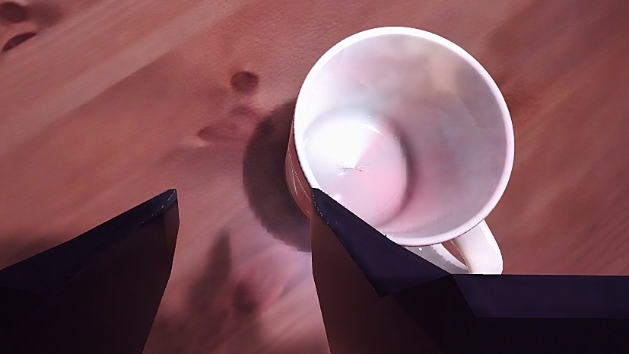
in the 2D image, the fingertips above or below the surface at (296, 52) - below
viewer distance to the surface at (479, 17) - 0.272 meters
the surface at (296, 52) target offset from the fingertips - right: 0.020 meters, up: 0.015 meters and forward: 0.150 meters
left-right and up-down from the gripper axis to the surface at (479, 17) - right: 0.129 meters and up: 0.032 meters
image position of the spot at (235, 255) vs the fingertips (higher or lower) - lower
